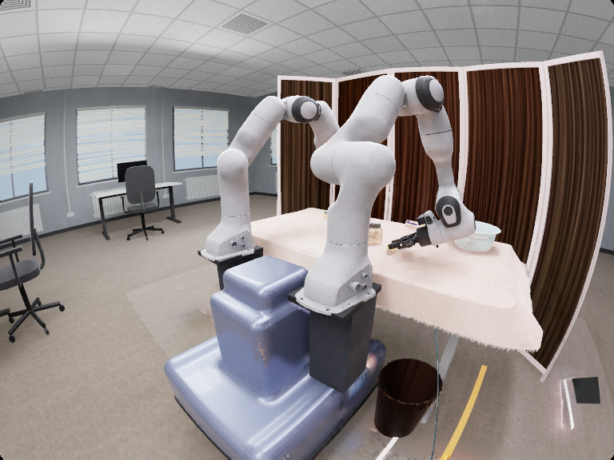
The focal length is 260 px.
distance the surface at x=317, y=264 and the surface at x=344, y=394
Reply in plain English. roughly 48.5 cm
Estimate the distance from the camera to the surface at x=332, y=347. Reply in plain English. It's about 70.4 cm away.
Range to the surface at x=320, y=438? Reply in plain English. Roughly 68.0 cm.
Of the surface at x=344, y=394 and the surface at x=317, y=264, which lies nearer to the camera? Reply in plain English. Pretty sure it's the surface at x=317, y=264.
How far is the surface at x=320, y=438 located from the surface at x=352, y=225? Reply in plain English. Looks like 70.8 cm.
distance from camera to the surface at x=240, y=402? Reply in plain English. About 68.6 cm from the camera.
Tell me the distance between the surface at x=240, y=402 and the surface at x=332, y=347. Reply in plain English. About 35.1 cm apart.
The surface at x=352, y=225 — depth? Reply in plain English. 61.4 cm.
